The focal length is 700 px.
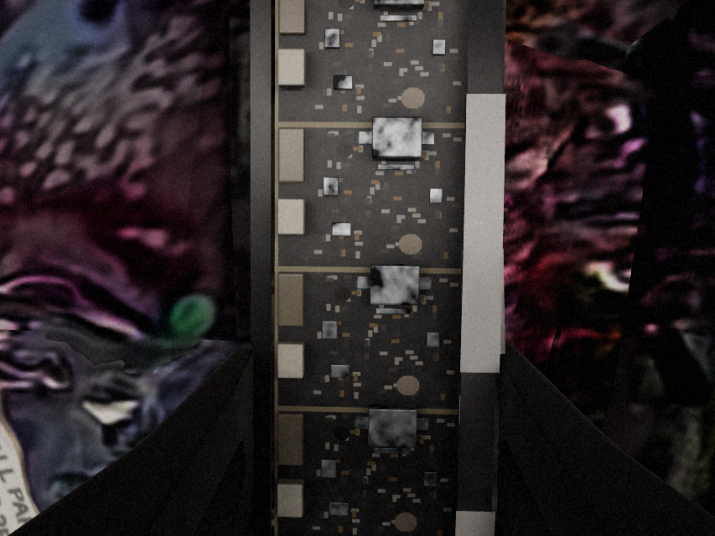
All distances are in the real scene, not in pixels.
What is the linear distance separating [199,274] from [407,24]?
0.074m

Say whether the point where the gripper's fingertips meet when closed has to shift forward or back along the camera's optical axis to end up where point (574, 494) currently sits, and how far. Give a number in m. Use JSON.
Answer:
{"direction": "back", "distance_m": 0.045}

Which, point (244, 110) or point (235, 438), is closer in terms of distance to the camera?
point (235, 438)

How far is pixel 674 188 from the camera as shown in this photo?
0.495 ft

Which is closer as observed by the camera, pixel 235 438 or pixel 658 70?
pixel 235 438

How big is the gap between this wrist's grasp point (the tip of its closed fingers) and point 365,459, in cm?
1.3

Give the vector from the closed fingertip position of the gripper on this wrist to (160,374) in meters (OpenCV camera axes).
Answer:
(-0.045, 0.005, 0.037)

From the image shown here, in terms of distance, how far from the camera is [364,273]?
0.110 meters

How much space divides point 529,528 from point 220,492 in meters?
0.044

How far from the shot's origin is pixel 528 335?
0.156 meters

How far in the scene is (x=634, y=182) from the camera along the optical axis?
0.150m

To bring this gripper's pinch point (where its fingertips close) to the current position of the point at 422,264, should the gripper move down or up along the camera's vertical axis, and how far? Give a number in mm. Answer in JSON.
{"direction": "up", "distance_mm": 18}

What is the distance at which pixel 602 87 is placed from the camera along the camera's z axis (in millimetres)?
148

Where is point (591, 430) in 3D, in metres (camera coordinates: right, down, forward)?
(0.027, 0.019, 0.080)

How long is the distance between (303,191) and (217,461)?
0.043 meters

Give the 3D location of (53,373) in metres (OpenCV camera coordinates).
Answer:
(-0.068, 0.024, 0.156)

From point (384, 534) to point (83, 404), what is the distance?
7.9 cm

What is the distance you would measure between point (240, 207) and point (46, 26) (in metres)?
0.060

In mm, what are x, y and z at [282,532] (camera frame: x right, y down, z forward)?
(-12, 43, 113)

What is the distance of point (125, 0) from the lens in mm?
156

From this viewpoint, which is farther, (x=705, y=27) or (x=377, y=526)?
(x=705, y=27)

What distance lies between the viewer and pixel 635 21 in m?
0.153

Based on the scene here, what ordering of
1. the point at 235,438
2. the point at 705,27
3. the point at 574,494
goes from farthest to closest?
the point at 705,27, the point at 235,438, the point at 574,494

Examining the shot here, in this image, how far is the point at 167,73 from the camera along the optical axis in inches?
6.00

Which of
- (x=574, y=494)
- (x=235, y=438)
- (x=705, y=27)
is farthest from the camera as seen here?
(x=705, y=27)

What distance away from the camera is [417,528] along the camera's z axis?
4.44 inches
